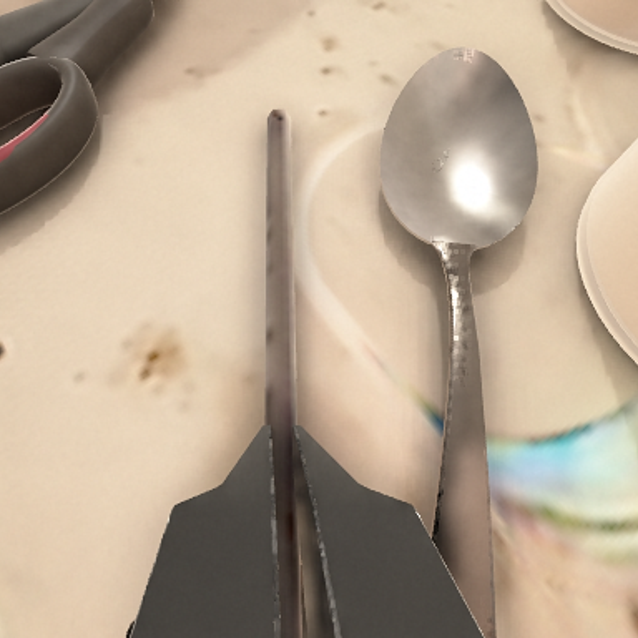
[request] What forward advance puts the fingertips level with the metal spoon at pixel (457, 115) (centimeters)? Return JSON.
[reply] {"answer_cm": 4.5}
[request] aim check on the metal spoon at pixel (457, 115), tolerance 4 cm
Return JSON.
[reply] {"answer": false}
